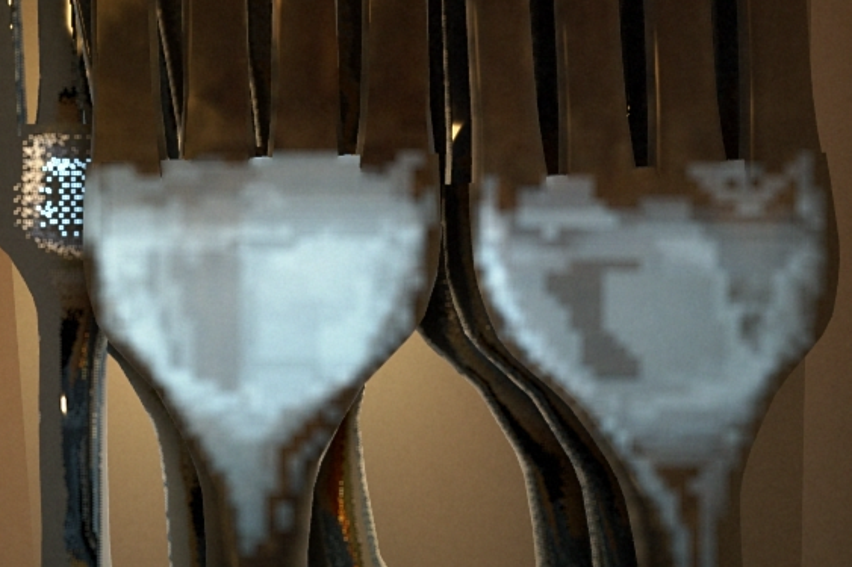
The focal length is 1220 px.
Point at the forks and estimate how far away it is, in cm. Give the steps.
Pixel: (677, 321)
Edge pixels: (482, 300), (836, 292)
Apparent size = sqrt((836 - 482)**2 + (300 - 292)**2) = 354 px
Physical size ~ 2.4 cm
Distance from the camera = focal length * physical size / apparent size = 1220 * 2.4 / 354 = 8.3 cm
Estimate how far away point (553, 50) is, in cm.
8.8
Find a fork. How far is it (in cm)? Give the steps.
Pixel: (315, 285)
Edge pixels: (89, 297), (429, 297)
Apparent size = 429 - 89 = 340 px
Physical size ~ 2.3 cm
Distance from the camera = focal length * physical size / apparent size = 1220 * 2.3 / 340 = 8.3 cm
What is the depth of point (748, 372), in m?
0.083
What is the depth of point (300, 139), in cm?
8.5
